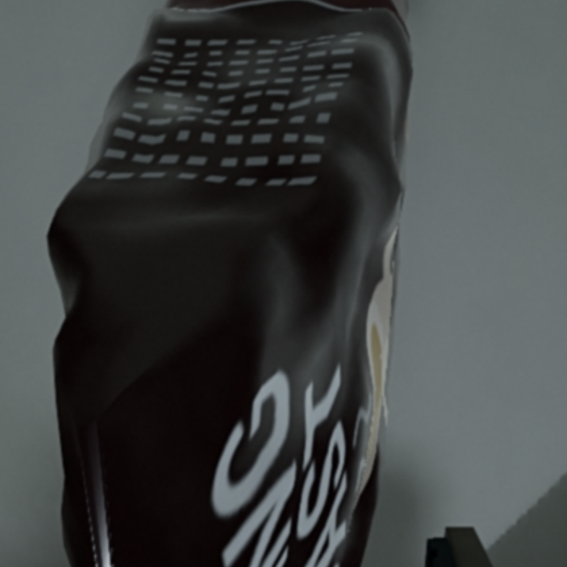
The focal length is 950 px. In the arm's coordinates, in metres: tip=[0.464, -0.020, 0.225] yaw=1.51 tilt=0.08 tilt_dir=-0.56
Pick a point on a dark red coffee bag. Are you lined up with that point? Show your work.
Dark red coffee bag: pixel (202, 198)
Where the gripper would land: (234, 181)
Error right in the image: about 0.001 m
Error up in the image: about 0.056 m
Image right, in the arm's axes = (cos(yaw), sin(yaw)) = (cos(1.51), sin(1.51)) = (0.061, 0.998)
Image up, in the arm's axes = (-sin(yaw), cos(yaw)) = (-0.998, 0.061)
Move = error right * image right + error up * image up = 0.001 * (0.061, 0.998) + 0.056 * (-0.998, 0.061) = (-0.056, 0.004) m
Target = tip + move = (0.464, -0.020) + (-0.056, 0.004) = (0.408, -0.016) m
Distance to move = sqrt((-0.056)^2 + 0.004^2) = 0.056 m
Lined up (within 0.02 m)? 0.056 >= 0.02, so no
